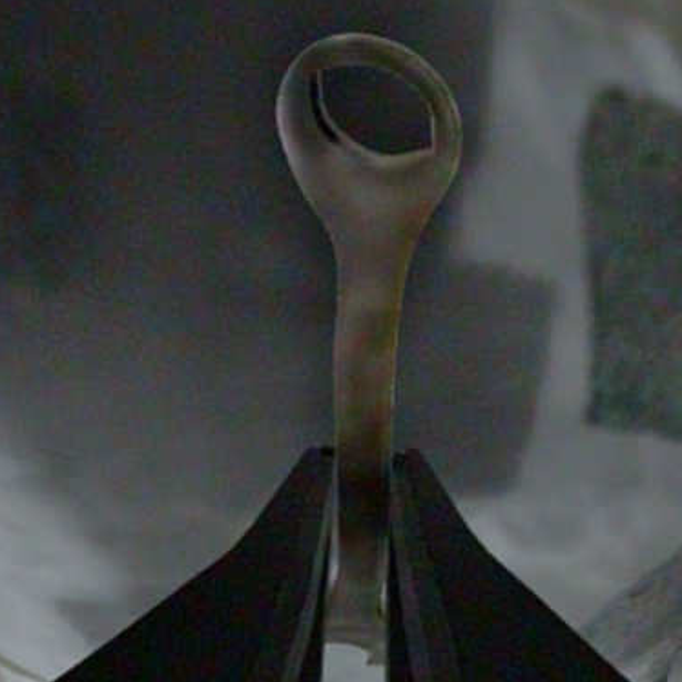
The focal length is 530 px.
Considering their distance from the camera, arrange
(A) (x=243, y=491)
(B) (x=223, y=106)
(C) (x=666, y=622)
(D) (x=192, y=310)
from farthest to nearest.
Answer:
(C) (x=666, y=622), (A) (x=243, y=491), (D) (x=192, y=310), (B) (x=223, y=106)

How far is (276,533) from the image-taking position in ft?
0.216

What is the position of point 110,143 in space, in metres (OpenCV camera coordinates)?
(-0.053, -0.043, 0.106)

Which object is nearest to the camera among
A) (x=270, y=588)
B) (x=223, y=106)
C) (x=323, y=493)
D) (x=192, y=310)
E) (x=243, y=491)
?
(x=270, y=588)

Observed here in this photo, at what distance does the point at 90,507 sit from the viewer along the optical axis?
6.39 inches

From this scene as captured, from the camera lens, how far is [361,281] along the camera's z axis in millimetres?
75

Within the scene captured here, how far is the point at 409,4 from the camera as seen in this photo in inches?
3.46

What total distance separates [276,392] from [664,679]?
0.269 m

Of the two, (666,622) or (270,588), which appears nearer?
(270,588)

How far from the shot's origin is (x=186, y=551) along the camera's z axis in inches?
6.57

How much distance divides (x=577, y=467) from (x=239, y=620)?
0.388ft

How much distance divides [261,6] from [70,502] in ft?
0.535

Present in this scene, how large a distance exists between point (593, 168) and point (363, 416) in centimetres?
7.2

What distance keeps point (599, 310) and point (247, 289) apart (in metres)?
0.083

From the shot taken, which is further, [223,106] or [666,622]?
[666,622]

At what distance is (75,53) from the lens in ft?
0.315

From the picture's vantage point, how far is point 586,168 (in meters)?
0.100

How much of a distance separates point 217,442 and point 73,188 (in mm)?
76

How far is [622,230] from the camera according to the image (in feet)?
0.346

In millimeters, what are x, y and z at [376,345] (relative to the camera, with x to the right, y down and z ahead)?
(5, 1, 79)

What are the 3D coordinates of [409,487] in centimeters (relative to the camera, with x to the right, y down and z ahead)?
(1.0, 2.3, 7.9)

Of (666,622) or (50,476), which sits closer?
(50,476)

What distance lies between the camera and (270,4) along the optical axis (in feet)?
0.295
